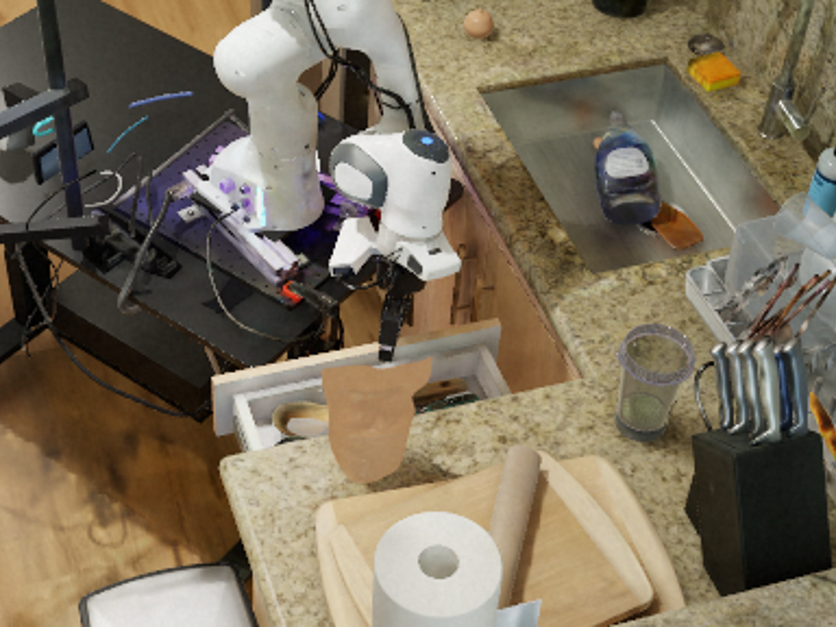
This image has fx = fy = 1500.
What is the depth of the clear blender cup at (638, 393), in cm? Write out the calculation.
Physical span ≈ 17.0 cm
Opposite edges: (621, 432), (670, 326)
Span in pixels = sqrt((670 - 621)^2 + (432 - 326)^2) = 117 px
Depth = focal length * physical span / span in pixels = 1500 * 17.0 / 117 = 217.9 cm
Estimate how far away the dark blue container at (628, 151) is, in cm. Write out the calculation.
Physical span ≈ 11.4 cm
Opposite edges: (594, 176), (657, 168)
Span in pixels = sqrt((657 - 594)^2 + (176 - 168)^2) = 64 px
Depth = focal length * physical span / span in pixels = 1500 * 11.4 / 64 = 267.2 cm
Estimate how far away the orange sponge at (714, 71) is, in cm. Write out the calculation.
Physical span ≈ 8.1 cm
Opposite edges: (692, 77), (735, 66)
Span in pixels = sqrt((735 - 692)^2 + (77 - 66)^2) = 44 px
Depth = focal length * physical span / span in pixels = 1500 * 8.1 / 44 = 276.1 cm
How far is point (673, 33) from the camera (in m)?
2.894
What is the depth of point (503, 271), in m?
2.599
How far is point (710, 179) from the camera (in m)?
2.773
